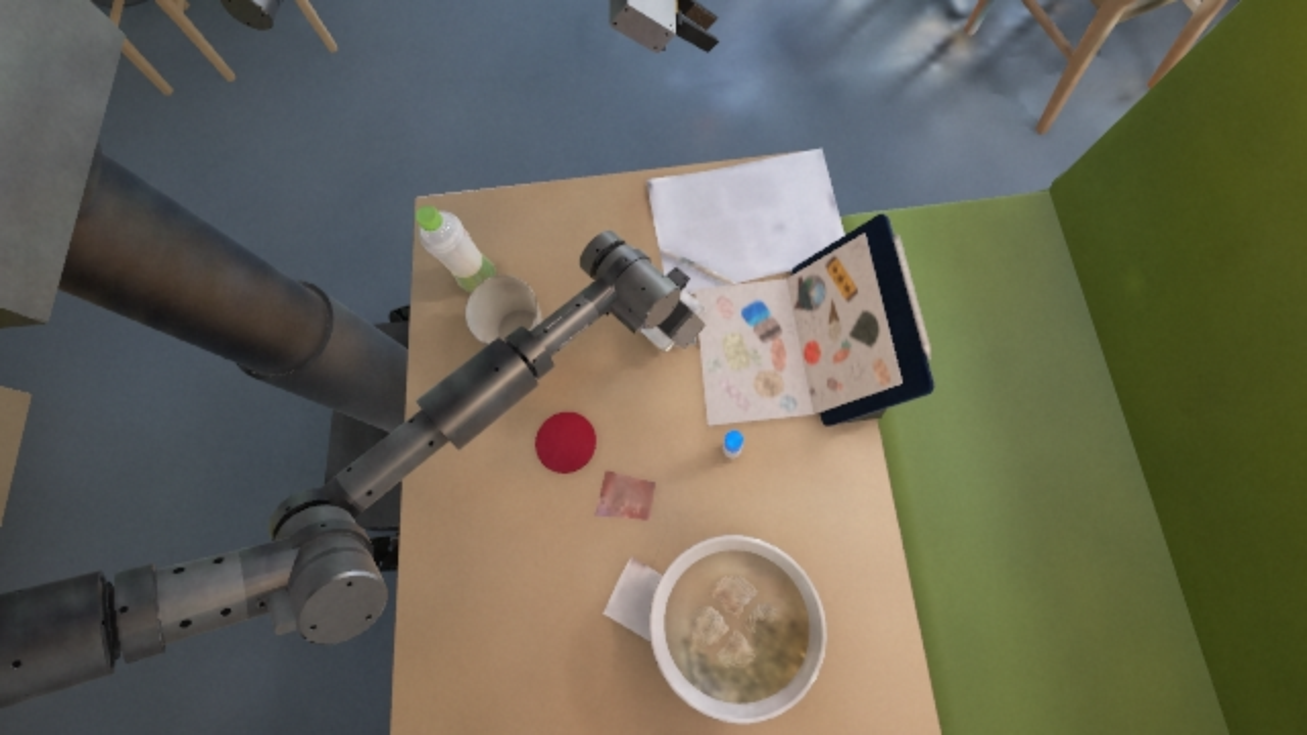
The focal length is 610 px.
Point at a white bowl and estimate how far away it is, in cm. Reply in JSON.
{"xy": [705, 562], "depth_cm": 77.9}
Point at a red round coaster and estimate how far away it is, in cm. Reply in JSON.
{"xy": [558, 448], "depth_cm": 91.6}
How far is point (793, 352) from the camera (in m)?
0.92
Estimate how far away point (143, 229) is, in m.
0.60
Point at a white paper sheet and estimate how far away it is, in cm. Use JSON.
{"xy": [772, 227], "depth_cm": 99.5}
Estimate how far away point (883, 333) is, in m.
0.81
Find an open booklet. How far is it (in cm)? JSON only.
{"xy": [834, 337], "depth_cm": 87.4}
